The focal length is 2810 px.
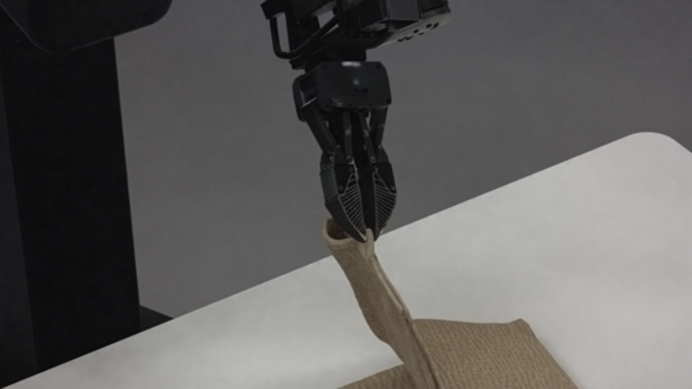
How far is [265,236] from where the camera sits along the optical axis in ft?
14.883

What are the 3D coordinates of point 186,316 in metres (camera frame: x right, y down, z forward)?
(-0.176, 0.135, 3.095)

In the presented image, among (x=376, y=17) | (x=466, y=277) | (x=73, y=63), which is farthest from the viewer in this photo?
(x=73, y=63)

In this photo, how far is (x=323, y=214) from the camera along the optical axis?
180.43 inches

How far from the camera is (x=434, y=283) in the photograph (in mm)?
3129

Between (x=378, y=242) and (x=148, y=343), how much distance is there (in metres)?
0.307

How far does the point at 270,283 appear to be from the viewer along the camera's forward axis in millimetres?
3138

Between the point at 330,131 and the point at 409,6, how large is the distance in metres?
0.158

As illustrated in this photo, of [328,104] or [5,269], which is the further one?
[5,269]

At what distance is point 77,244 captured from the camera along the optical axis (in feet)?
11.469

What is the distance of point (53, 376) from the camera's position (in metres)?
3.016

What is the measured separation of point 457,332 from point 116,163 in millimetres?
679

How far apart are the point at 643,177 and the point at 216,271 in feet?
4.304

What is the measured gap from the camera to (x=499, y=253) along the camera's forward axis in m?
3.171

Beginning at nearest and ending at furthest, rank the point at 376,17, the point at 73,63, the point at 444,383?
the point at 376,17 → the point at 444,383 → the point at 73,63

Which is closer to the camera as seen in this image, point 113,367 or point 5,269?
point 113,367

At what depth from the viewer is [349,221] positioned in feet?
8.852

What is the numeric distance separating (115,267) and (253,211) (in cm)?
105.7

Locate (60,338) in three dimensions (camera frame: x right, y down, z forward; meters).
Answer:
(-0.362, 0.183, 3.558)

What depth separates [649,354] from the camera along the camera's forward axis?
301.4 cm

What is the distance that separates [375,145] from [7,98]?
0.741 metres

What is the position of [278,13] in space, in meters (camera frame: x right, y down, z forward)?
(-0.067, -0.179, 2.783)

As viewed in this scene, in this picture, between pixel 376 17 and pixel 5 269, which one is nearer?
pixel 376 17
